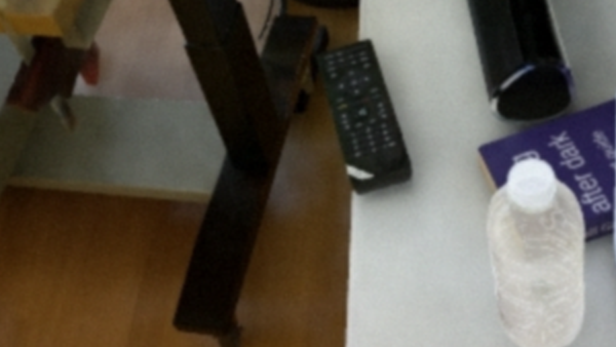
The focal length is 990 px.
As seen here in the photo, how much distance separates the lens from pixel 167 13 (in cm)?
201.4

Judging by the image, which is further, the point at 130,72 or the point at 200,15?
the point at 130,72

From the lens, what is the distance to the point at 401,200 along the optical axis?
2.806 feet

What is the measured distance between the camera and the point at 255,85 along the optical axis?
147.3 cm

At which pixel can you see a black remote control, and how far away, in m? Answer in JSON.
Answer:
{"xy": [376, 122], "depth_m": 0.878}

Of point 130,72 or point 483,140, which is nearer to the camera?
point 483,140

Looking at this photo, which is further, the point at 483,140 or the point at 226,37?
the point at 226,37

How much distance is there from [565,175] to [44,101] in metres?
0.53

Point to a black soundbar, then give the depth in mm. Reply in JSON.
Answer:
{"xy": [506, 33], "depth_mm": 840}

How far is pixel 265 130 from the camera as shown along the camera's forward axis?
1.54 meters

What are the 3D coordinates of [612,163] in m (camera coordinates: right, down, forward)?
(0.248, -0.008, 0.796)

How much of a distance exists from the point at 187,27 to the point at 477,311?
69.3cm

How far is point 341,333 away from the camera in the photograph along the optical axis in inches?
59.53

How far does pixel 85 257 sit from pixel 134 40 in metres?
0.50

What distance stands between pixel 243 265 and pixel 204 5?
41.6cm

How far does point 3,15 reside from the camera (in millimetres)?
946

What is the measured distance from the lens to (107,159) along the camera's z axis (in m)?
1.65

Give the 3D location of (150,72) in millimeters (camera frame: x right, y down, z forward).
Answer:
(-302, -194, 1925)

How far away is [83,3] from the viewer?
3.343ft

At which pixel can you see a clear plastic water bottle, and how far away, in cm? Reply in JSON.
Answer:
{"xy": [530, 306], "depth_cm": 68.2}
